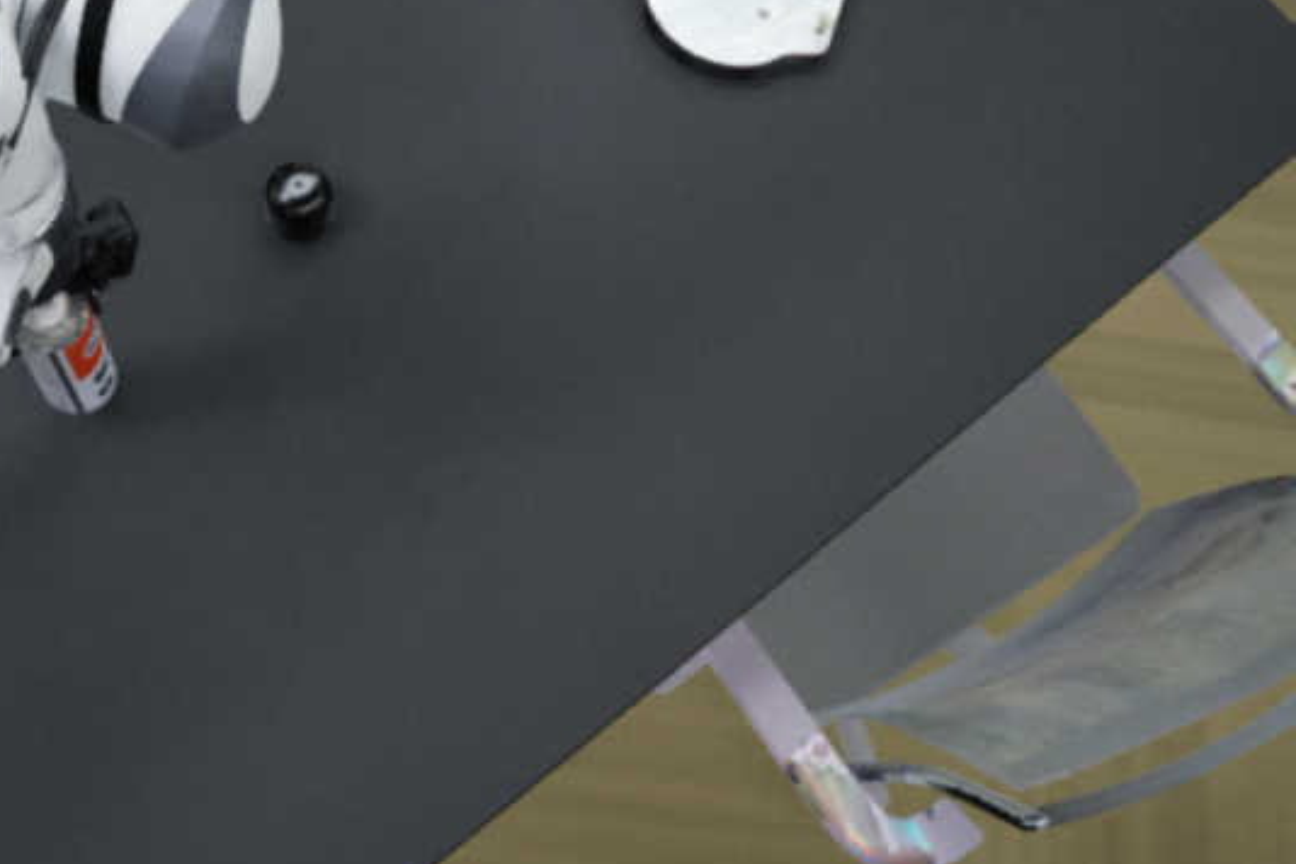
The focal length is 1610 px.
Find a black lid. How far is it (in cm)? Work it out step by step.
Location: (299, 202)
Edges: (298, 160), (298, 242)
Span in the image = 242 − 160 = 82 px
Actual span ≈ 6.4 cm
Distance from the camera = focal length × actual span / span in the image = 1610 × 6.4 / 82 = 125.7 cm
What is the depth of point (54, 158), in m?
0.834
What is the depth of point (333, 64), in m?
1.322
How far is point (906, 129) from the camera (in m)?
1.364
